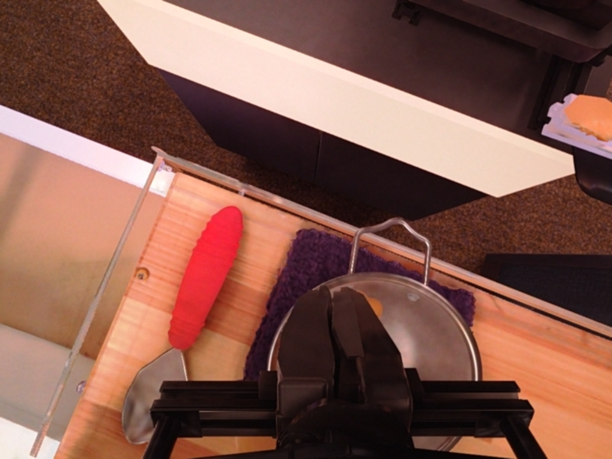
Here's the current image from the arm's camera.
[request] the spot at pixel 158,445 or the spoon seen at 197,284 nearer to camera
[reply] The spot at pixel 158,445
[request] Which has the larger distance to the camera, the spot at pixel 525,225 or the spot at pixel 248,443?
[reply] The spot at pixel 525,225
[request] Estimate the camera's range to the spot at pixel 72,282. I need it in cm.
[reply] Around 31.3 cm
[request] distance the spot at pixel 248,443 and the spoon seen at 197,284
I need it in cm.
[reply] Around 8.4 cm
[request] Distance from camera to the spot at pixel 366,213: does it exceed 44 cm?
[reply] Yes
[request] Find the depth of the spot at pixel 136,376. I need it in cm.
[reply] Around 20.3 cm
